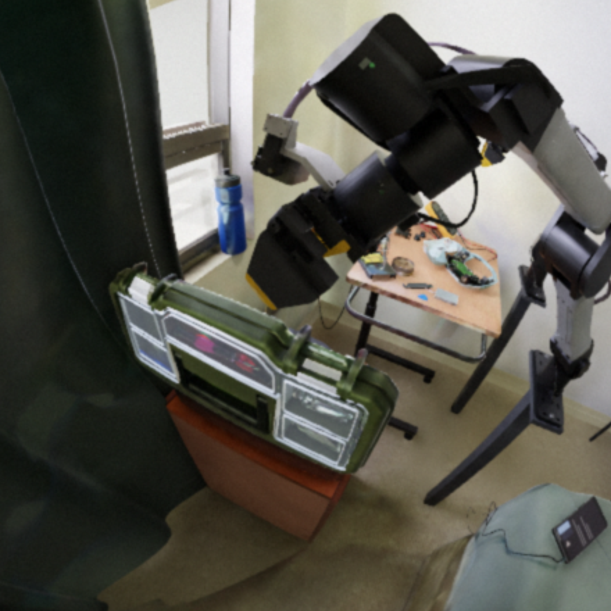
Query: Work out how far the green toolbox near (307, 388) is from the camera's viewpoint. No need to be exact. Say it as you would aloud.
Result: thirty-one centimetres
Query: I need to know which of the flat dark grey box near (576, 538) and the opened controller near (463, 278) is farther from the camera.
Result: the opened controller
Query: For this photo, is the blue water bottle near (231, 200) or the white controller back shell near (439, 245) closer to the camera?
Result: the blue water bottle
